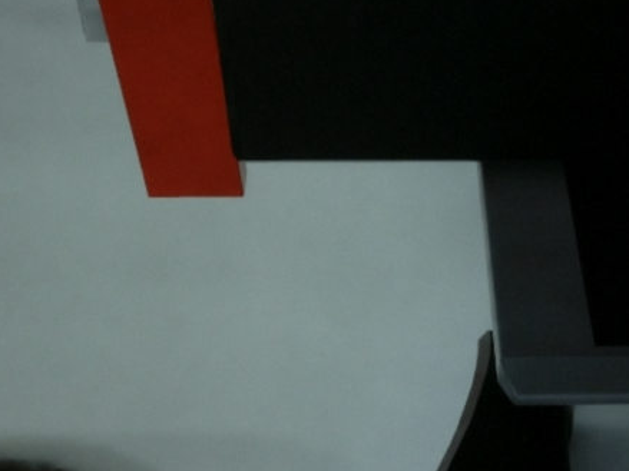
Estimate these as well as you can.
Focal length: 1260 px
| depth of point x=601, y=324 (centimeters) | 9.2 |
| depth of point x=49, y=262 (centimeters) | 38.5 |
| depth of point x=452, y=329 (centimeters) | 39.9 |
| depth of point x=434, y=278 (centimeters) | 38.3 |
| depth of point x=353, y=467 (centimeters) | 45.0 |
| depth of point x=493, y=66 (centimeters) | 9.8 |
